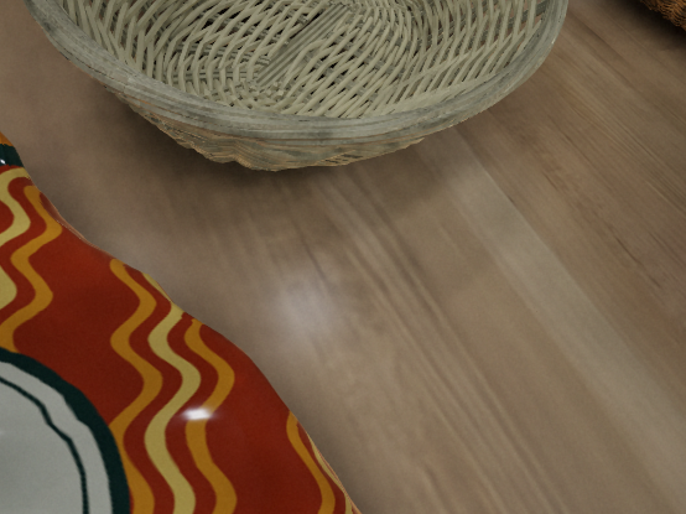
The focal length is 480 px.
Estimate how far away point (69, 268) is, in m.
0.098
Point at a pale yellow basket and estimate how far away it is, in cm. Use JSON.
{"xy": [185, 117], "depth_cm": 10.5}
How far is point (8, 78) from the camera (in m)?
0.169
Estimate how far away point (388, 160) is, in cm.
18.9
